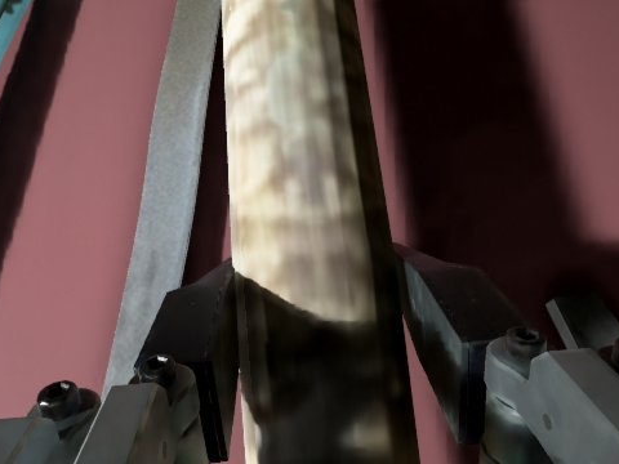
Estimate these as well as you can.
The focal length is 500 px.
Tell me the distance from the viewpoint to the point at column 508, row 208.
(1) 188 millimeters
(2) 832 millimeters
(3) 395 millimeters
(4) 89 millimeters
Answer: (1)
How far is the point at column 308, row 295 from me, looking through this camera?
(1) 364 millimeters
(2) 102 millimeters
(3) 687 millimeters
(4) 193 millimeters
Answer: (2)
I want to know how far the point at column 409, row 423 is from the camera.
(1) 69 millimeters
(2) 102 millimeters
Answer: (2)
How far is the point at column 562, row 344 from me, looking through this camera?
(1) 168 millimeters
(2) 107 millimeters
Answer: (1)
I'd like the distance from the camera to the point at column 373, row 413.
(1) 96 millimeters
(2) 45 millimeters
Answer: (1)
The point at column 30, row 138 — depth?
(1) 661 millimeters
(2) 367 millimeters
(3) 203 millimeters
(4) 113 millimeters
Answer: (3)
